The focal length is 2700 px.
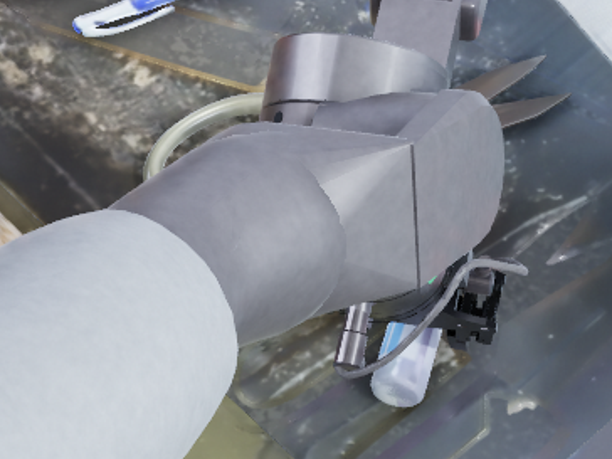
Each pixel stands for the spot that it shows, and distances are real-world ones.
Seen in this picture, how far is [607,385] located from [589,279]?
5.6cm

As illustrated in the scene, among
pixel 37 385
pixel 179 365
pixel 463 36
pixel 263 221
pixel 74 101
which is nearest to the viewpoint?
pixel 37 385

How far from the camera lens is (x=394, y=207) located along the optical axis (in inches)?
36.18

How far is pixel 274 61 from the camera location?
992 mm

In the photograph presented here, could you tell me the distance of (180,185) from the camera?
87.7 cm

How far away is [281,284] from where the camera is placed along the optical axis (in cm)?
88.5

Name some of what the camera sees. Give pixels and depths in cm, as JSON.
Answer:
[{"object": "scissors", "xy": [179, 130], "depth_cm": 134.9}]

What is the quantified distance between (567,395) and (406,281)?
359 millimetres

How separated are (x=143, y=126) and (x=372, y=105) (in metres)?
0.414

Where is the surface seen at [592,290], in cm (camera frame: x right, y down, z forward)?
(13.8, 2.9, 129.9)

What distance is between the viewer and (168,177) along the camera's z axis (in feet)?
2.900

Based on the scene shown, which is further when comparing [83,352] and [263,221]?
[263,221]

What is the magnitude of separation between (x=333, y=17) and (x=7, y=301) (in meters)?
0.664

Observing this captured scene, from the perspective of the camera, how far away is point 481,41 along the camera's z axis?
138.0 cm

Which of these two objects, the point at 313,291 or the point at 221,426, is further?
the point at 221,426

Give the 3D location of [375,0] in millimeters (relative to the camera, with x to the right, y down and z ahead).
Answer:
(29, -95, 1116)

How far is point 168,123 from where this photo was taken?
4.478 feet

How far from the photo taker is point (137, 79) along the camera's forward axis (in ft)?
4.520
